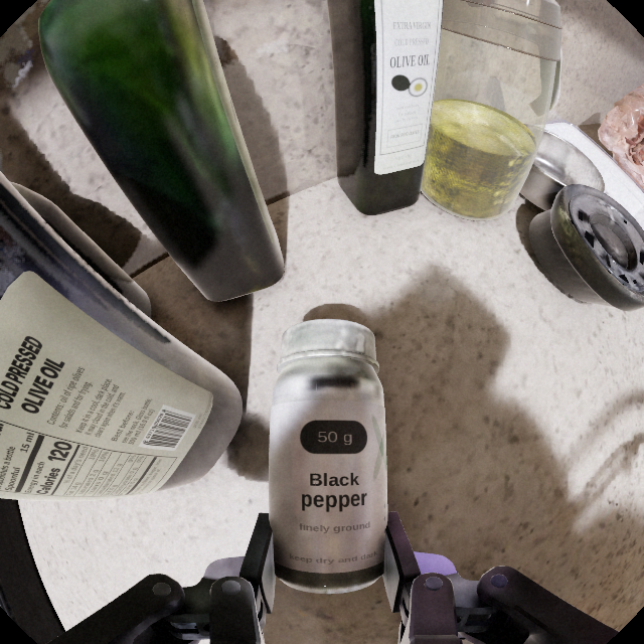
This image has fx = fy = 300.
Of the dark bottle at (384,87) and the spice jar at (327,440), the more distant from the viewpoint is the dark bottle.
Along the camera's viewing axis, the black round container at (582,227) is 132 millimeters out.
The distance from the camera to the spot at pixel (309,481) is 85 millimeters.
